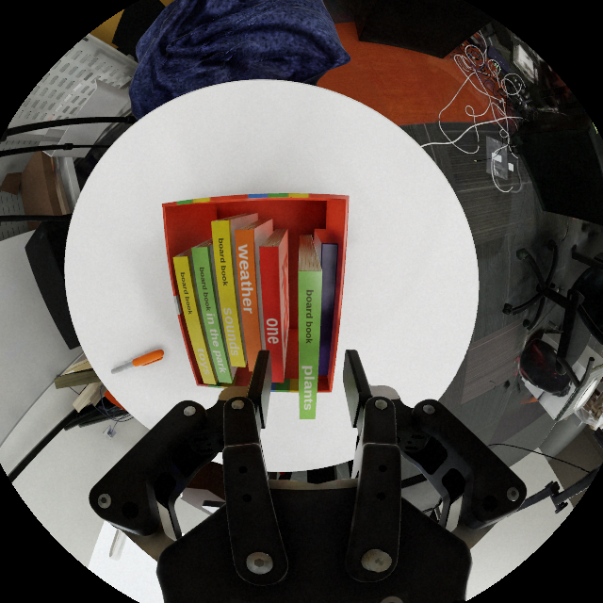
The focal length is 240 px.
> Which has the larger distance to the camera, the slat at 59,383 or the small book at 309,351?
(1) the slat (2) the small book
(1)
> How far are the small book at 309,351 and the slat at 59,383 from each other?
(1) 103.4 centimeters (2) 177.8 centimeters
(1)
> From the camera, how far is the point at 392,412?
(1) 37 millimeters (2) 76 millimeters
(2)
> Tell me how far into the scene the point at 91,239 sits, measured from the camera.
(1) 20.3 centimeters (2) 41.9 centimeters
(1)
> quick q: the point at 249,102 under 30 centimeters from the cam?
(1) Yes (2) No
(1)
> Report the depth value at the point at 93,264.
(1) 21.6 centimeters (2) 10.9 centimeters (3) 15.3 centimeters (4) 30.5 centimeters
(1)
